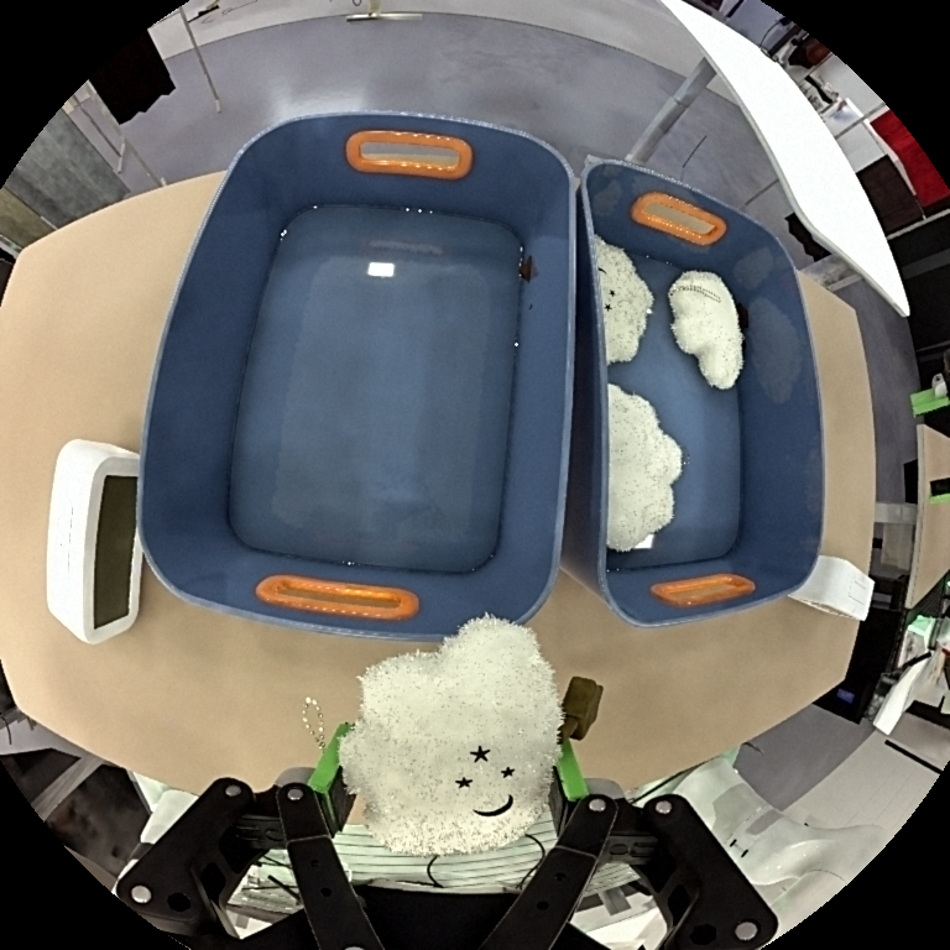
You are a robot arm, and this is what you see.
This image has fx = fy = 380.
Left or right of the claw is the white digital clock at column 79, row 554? left
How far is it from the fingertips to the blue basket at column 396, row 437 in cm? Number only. 17
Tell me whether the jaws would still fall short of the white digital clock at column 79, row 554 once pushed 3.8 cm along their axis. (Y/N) N
